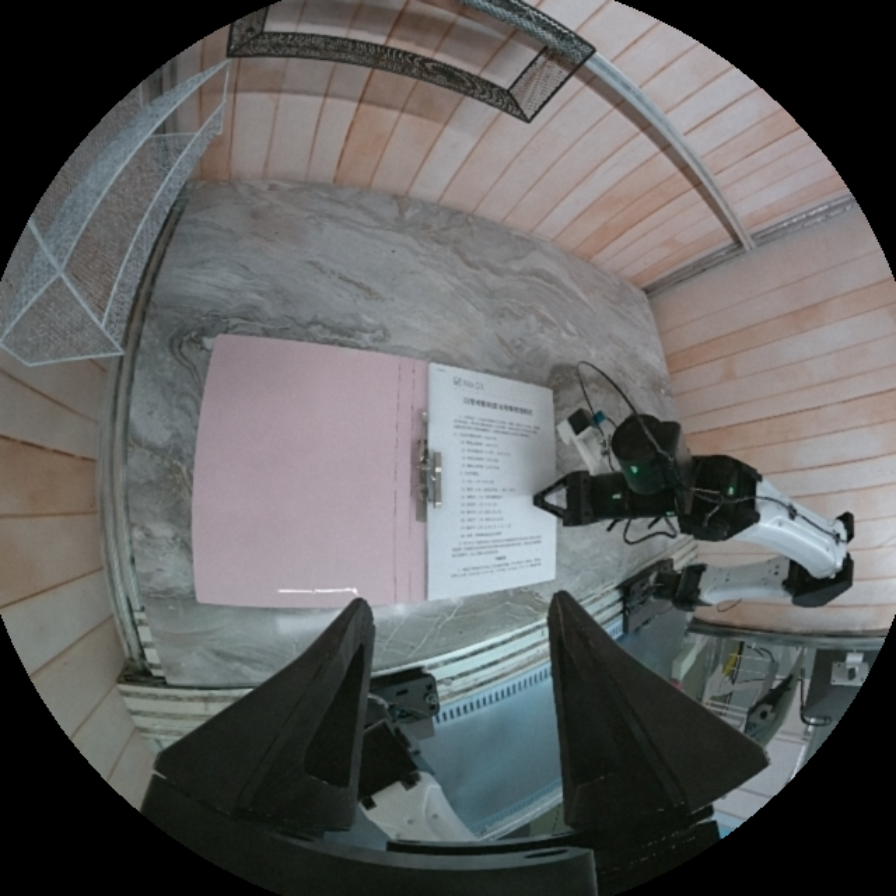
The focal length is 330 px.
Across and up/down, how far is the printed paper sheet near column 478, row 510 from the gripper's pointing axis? Right 29 millimeters, down 163 millimeters
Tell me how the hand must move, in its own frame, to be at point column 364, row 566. Left 101 millimeters, down 182 millimeters, forward 189 millimeters
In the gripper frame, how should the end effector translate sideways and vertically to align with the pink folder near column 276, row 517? Left 189 millimeters, down 113 millimeters
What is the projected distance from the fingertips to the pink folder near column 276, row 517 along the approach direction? 182 millimeters
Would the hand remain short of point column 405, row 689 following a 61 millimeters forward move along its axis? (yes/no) Yes
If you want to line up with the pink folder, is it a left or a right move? Left
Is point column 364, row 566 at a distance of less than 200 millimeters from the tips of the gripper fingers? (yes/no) No
